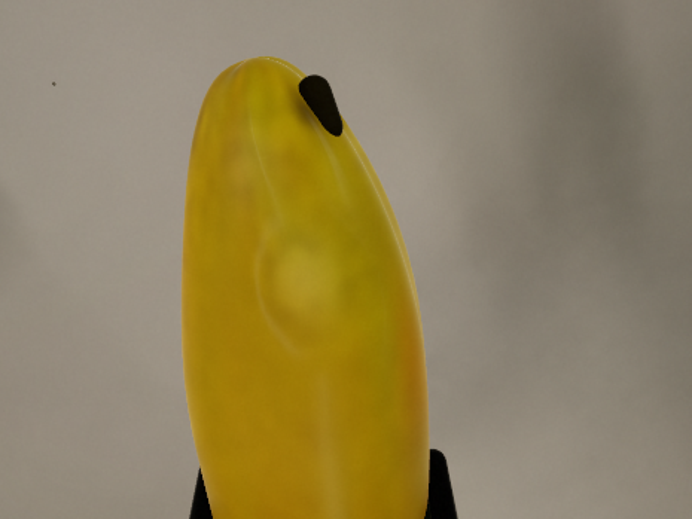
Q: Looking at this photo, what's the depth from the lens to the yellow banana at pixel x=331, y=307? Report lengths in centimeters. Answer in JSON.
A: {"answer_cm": 8.3}
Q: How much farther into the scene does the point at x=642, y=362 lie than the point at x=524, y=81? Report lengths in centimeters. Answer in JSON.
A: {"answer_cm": 7.3}
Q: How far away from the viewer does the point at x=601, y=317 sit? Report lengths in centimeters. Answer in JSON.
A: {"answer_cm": 32.3}
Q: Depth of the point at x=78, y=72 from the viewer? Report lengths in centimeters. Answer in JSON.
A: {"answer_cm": 26.2}
